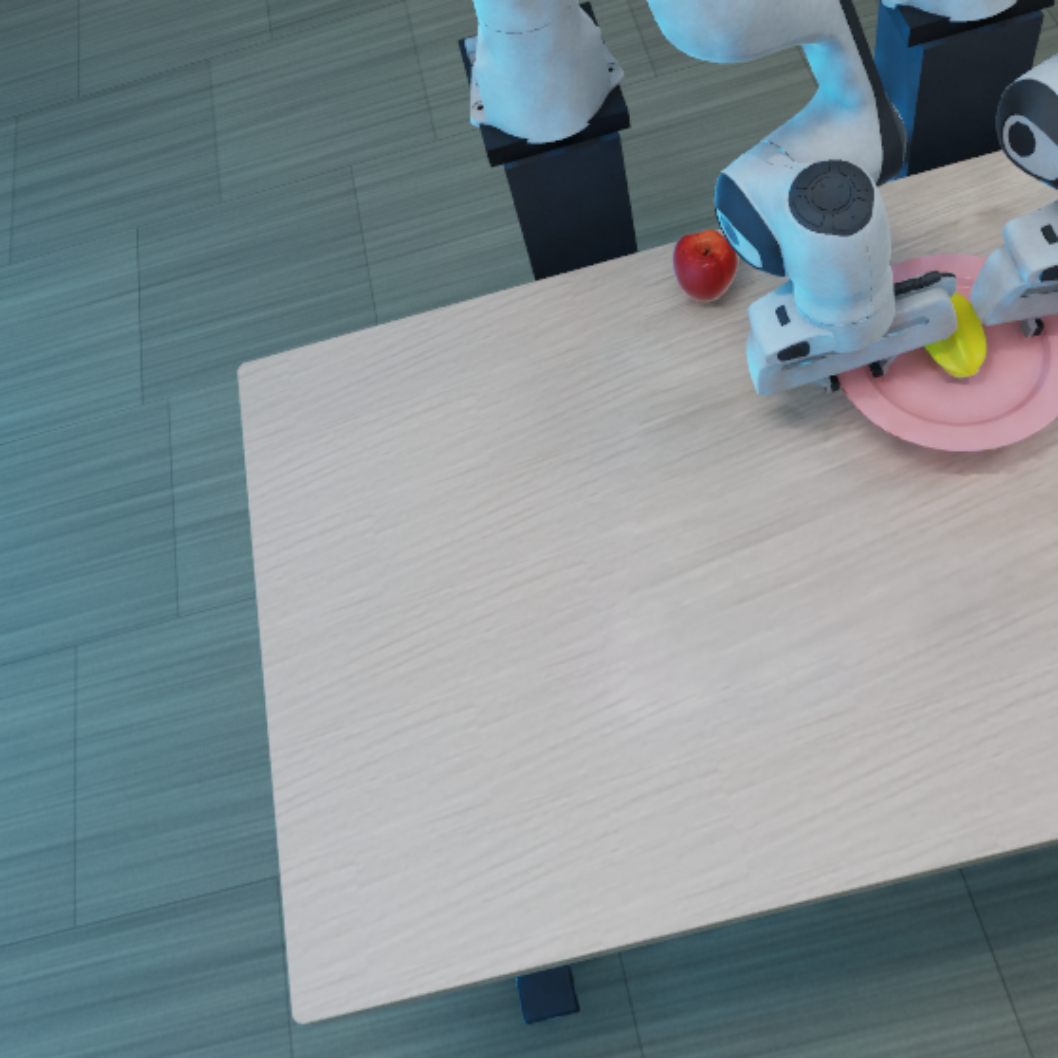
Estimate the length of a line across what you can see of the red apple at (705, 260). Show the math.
Physical span ≈ 8.0 cm
Edges: (705, 229), (705, 301)
Apparent span = 301 - 229 = 72 px
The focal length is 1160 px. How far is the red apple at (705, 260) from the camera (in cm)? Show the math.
Distance from the camera = focal length * physical span / apparent span = 1160 * 8.0 / 72 = 128.9 cm
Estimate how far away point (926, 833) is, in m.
1.035
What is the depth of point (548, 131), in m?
1.330
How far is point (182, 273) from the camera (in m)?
2.495
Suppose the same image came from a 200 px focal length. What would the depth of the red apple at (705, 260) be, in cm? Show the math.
Distance from the camera = focal length * physical span / apparent span = 200 * 8.0 / 72 = 22.2 cm
